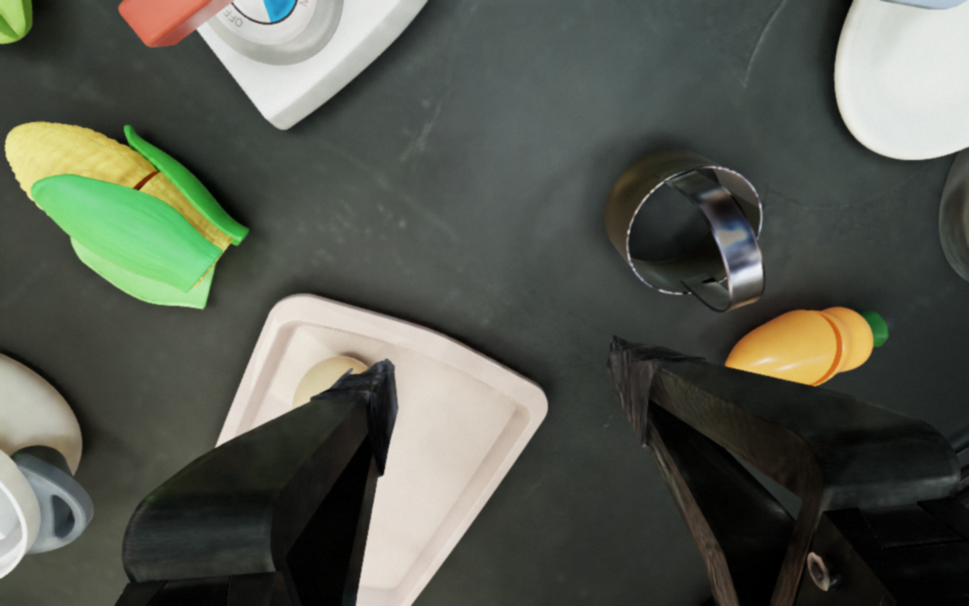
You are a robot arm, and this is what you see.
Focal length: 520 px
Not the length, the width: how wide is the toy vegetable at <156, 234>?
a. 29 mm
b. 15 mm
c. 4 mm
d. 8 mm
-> a
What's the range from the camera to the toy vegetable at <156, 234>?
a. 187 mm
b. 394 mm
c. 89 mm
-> a
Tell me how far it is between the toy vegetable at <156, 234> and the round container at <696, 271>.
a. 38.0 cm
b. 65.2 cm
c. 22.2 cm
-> c
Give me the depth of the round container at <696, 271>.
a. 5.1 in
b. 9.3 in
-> b
